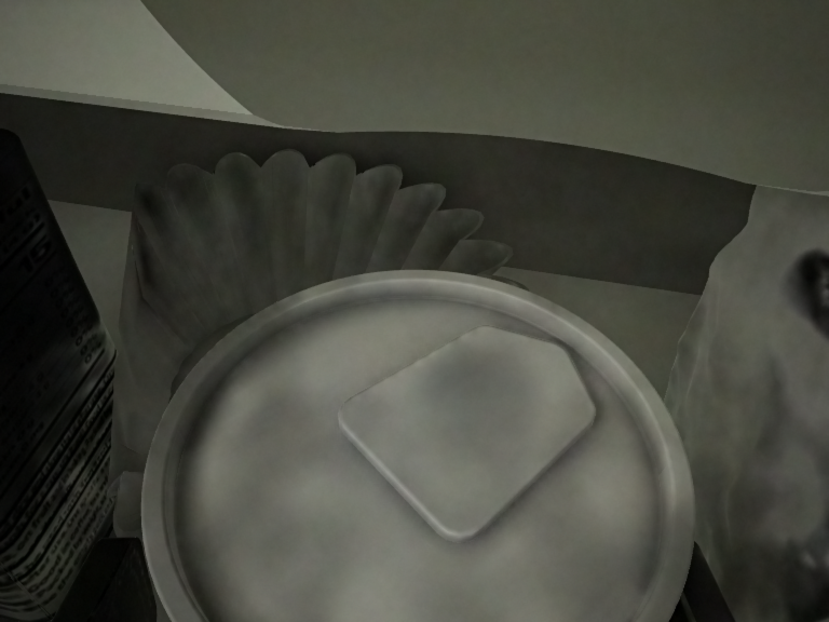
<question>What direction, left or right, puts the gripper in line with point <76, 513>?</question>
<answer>left</answer>
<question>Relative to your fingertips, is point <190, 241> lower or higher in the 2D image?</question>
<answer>higher</answer>
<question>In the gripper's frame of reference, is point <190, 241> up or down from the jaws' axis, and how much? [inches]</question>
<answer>down: 1.0 in</answer>
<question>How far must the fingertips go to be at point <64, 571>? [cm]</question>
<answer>18.0 cm</answer>
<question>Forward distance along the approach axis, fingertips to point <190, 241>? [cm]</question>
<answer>22.8 cm</answer>
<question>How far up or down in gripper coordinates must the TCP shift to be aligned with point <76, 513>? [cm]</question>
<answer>down: 8.2 cm</answer>
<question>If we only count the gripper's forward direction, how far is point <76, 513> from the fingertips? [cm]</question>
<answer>9.4 cm</answer>
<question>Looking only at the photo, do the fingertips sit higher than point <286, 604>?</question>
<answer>yes</answer>
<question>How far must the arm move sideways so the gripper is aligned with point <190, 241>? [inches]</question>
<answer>left: 4.3 in</answer>
